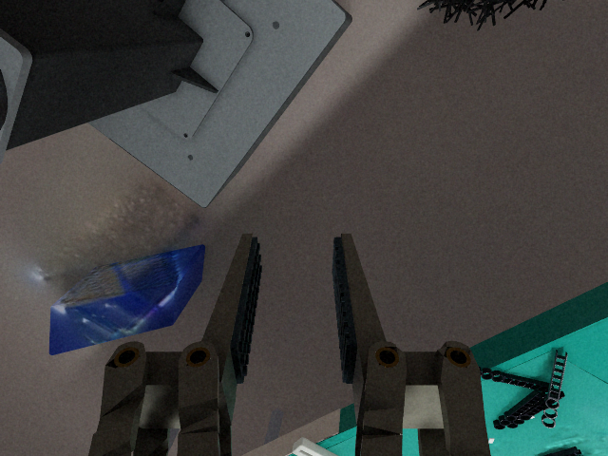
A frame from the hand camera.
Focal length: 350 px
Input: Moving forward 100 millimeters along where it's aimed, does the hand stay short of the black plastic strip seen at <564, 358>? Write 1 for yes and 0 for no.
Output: 0
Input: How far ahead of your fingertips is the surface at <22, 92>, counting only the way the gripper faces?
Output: About 214 millimeters along the axis.
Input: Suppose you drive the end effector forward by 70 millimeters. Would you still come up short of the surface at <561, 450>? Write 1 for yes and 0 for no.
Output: 0
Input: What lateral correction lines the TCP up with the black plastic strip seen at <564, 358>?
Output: Best guess: 211 millimeters right.
